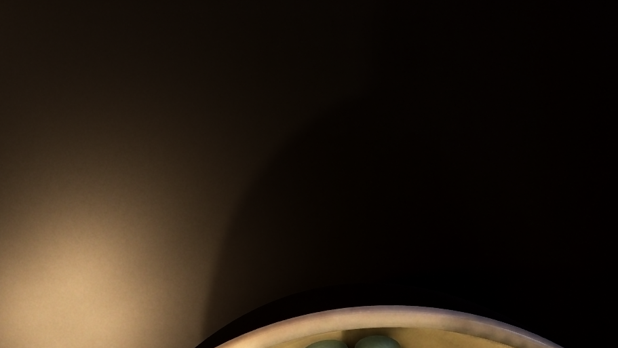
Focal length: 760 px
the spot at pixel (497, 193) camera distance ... 18.0 centimeters
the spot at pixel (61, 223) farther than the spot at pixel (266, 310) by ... 4.5 centimeters
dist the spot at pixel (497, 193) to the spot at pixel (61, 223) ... 10.3 centimeters
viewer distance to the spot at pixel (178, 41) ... 17.0 centimeters
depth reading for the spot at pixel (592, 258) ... 18.4 centimeters
